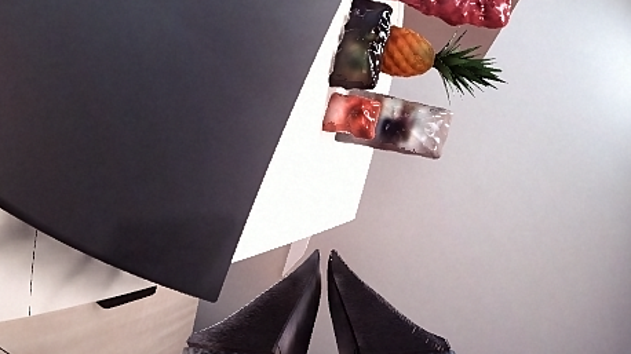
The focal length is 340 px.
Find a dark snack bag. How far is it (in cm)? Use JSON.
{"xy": [363, 15], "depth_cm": 39.8}
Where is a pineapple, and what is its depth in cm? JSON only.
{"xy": [409, 57], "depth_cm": 45.6}
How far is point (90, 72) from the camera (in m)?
0.060
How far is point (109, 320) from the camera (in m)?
1.014
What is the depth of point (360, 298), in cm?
10.5
